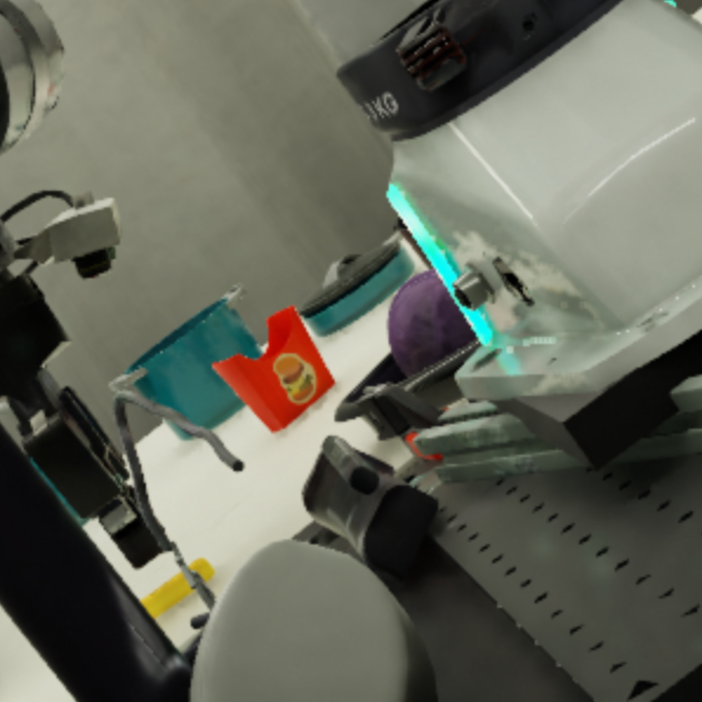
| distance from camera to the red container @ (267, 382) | 1.411 m |
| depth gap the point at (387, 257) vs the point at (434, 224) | 0.911 m |
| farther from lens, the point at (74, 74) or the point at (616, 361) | the point at (74, 74) |
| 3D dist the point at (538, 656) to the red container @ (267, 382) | 0.784 m |
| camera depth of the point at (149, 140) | 2.140 m |
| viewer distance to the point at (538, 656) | 0.640 m |
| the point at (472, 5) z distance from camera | 0.720 m |
